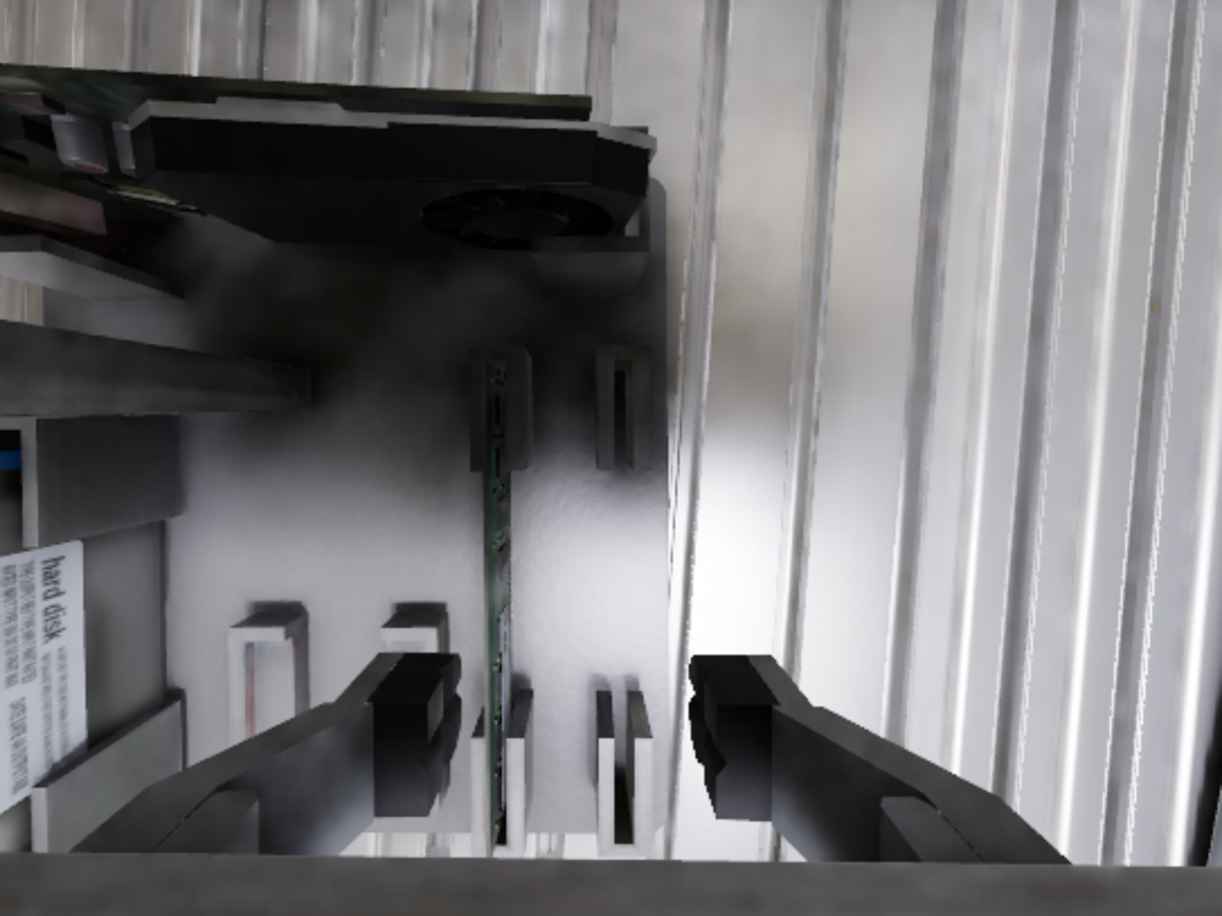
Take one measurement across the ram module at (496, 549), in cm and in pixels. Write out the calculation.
Physical span ≈ 13.2 cm
Edges: (495, 367), (499, 830)
Span in pixels = √((499 - 495)² + (830 - 367)²) = 463 px
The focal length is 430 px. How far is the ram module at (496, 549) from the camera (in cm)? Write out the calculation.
Depth = focal length × physical span / span in pixels = 430 × 13.2 / 463 = 12.3 cm
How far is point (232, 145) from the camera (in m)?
0.069
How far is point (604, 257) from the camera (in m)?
0.107
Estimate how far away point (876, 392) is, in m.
0.148
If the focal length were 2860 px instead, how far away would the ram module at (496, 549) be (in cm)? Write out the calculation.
Depth = focal length × physical span / span in pixels = 2860 × 13.2 / 463 = 81.5 cm
